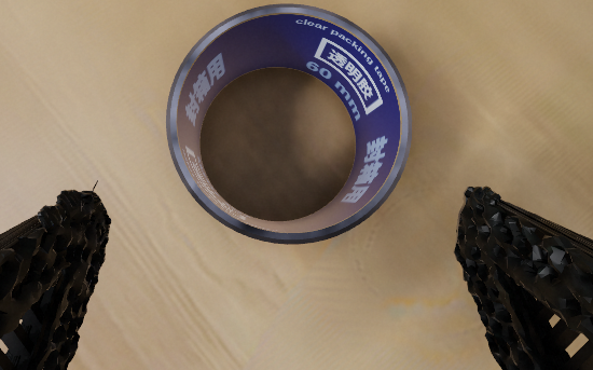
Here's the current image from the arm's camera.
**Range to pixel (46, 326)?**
0.067 metres

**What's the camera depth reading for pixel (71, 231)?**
0.070 metres

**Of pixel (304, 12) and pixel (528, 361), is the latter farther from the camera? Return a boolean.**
false

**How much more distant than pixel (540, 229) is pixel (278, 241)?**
0.040 metres

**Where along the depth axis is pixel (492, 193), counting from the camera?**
0.083 metres

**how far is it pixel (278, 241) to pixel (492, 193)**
0.059 metres

